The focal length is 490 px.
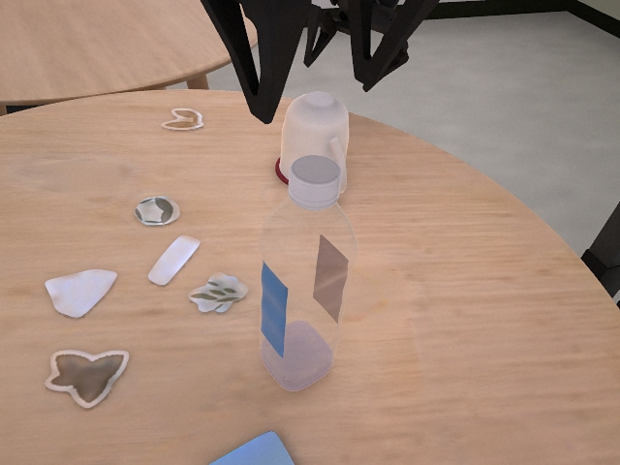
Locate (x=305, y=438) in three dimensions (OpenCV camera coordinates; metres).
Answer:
(-0.004, 0.166, 0.398)

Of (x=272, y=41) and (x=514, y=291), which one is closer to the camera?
(x=272, y=41)

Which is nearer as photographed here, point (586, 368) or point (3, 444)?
point (3, 444)

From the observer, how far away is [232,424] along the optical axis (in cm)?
40.1

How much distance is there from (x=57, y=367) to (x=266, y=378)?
0.587ft

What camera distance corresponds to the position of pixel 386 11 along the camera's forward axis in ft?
2.101

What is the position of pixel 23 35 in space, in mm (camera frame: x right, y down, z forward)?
(-523, -360, 903)

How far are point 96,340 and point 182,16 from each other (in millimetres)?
799

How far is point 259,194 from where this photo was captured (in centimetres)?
62.0

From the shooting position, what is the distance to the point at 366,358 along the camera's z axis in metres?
0.456

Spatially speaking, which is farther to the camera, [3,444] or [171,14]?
[171,14]

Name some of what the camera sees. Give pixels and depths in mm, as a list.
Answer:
- white paper scrap (77, 287): 488 mm
- brown sticker (84, 390): 410 mm
- clear plastic bottle (298, 250): 312 mm

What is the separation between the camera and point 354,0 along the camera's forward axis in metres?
0.277

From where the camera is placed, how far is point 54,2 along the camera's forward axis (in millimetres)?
1031

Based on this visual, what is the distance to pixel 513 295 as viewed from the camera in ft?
1.733

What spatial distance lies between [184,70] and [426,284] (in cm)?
57.6

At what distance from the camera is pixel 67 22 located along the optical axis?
960mm

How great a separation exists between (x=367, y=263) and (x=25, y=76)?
0.642 meters
